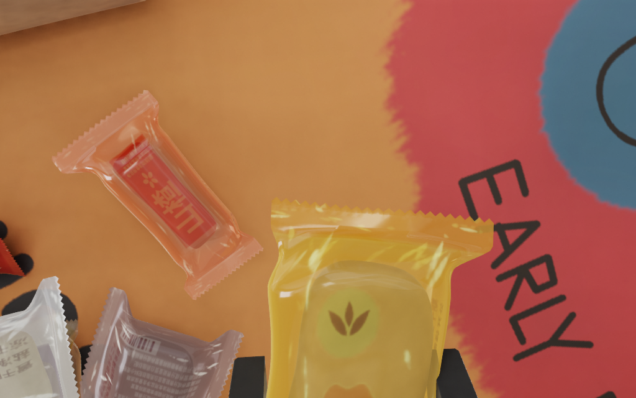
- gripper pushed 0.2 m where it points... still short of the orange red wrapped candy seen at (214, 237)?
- no
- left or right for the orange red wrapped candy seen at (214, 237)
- left
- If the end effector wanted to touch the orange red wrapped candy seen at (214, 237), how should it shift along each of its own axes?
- left by 0.042 m, down by 0.018 m and forward by 0.108 m
